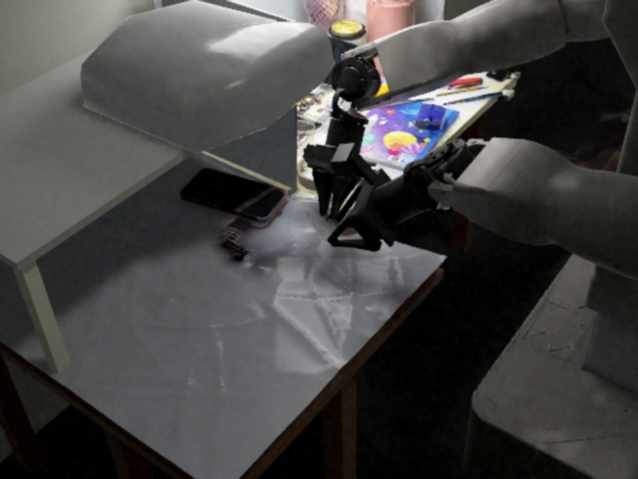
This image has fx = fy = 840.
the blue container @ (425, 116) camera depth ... 1.52 metres
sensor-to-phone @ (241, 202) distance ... 1.35 metres
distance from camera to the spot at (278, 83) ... 1.13 metres
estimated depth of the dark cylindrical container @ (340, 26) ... 1.66 metres
